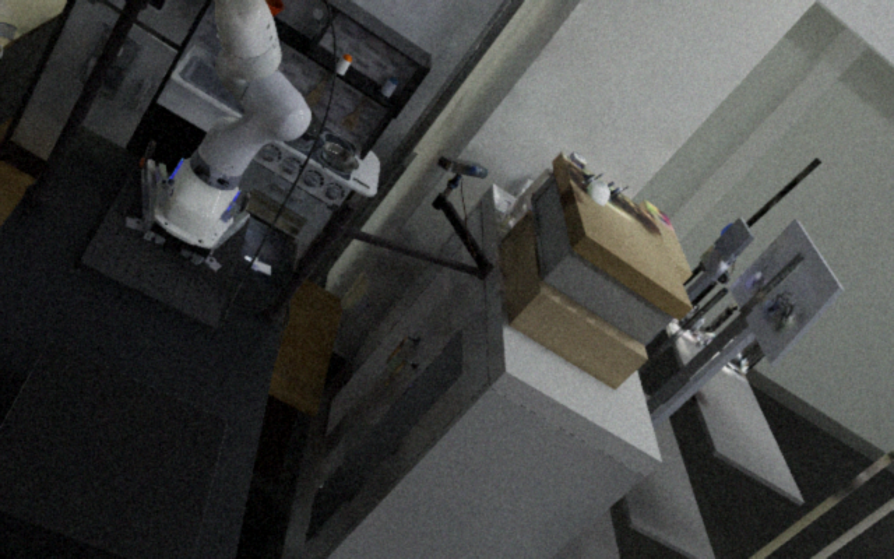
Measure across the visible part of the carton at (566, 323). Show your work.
True size: about 48.2 cm
Edges: (501, 245), (618, 386)
Size in pixels = sqrt((618 - 501)^2 + (386 - 245)^2) = 183 px
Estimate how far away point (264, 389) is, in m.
1.821
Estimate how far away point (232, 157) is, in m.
1.899
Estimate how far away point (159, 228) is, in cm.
188.4
